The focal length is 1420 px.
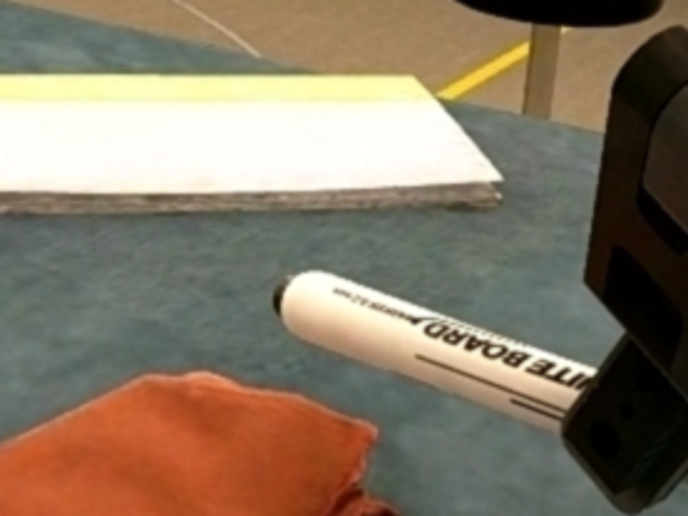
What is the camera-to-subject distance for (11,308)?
42.7cm

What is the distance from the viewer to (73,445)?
317 mm

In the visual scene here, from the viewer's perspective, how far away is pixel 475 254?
0.483 metres

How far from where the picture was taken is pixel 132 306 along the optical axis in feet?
1.420

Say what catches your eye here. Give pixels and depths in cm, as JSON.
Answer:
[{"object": "black marker", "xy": [418, 336], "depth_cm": 28.8}]

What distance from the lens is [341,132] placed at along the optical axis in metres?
0.565

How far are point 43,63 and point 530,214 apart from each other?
9.86 inches

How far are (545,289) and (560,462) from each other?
0.348 feet

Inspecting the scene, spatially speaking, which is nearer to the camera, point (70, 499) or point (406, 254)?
point (70, 499)

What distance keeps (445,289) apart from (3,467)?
0.187m

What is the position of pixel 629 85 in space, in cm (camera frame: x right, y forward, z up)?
(3.3, 16.3, 2.0)

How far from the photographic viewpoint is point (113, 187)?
498mm

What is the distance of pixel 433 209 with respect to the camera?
0.518m

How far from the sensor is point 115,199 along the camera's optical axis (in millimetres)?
500

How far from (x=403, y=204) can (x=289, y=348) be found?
0.118m

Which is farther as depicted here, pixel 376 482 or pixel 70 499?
pixel 376 482

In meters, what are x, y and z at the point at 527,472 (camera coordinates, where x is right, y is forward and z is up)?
(0.047, 0.359, -0.055)
